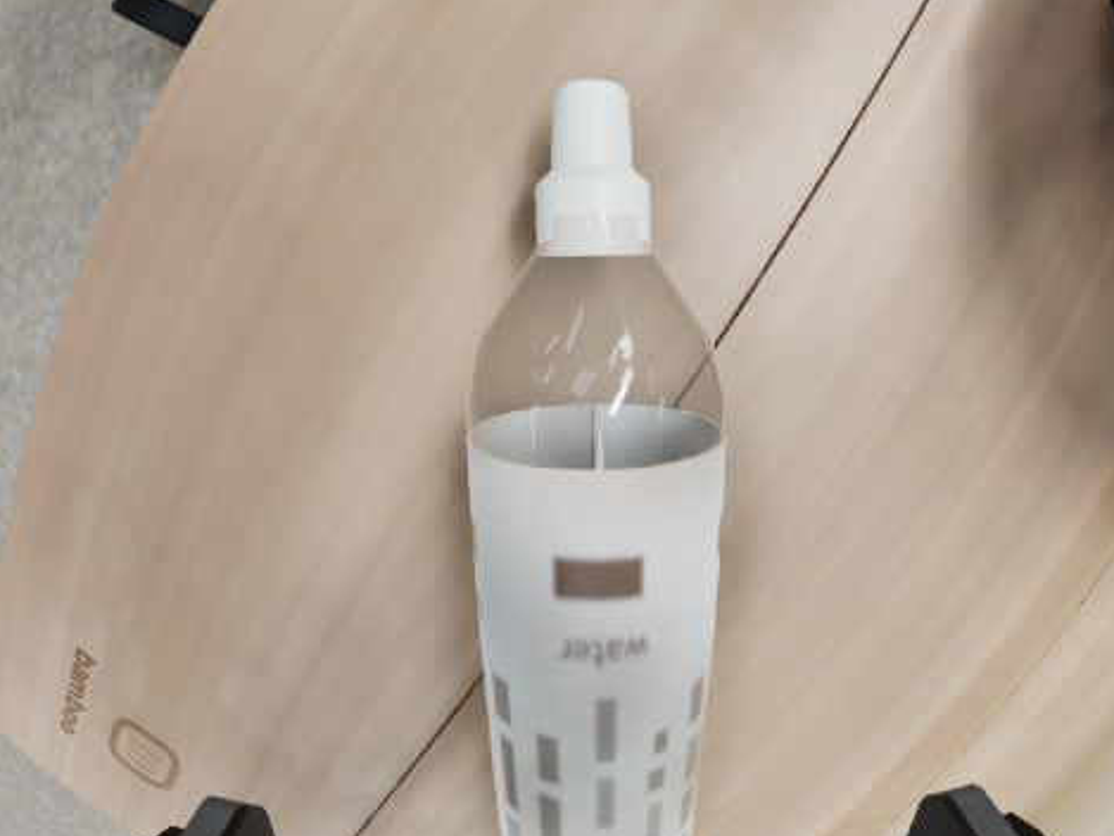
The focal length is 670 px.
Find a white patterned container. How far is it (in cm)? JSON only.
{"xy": [592, 568], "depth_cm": 10.6}
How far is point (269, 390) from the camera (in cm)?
15.1
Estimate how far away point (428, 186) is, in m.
0.14
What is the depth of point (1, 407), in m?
0.62
